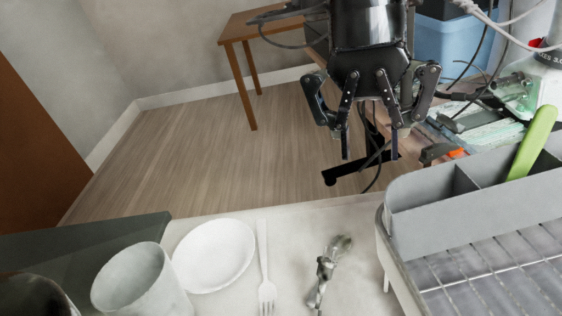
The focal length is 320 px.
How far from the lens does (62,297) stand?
0.423 feet

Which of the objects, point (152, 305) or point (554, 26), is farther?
point (554, 26)

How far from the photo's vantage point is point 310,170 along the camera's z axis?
2043 mm

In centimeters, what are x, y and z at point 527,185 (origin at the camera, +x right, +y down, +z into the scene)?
(26.0, 2.9, 33.3)

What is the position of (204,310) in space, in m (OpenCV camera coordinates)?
(-0.109, 0.219, 0.453)

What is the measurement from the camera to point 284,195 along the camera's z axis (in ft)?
6.287

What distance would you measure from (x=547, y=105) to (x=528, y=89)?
39.5 cm

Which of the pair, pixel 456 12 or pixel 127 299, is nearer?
pixel 127 299

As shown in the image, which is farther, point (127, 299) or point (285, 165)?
point (285, 165)

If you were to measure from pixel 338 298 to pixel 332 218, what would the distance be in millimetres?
141

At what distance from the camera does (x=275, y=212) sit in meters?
0.573

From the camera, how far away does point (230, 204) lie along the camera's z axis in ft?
6.410

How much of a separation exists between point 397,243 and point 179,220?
0.419m

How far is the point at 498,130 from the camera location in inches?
26.60

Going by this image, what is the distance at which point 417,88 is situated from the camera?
2.990ft

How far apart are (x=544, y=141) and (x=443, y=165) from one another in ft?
0.353

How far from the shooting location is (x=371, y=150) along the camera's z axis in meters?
1.775
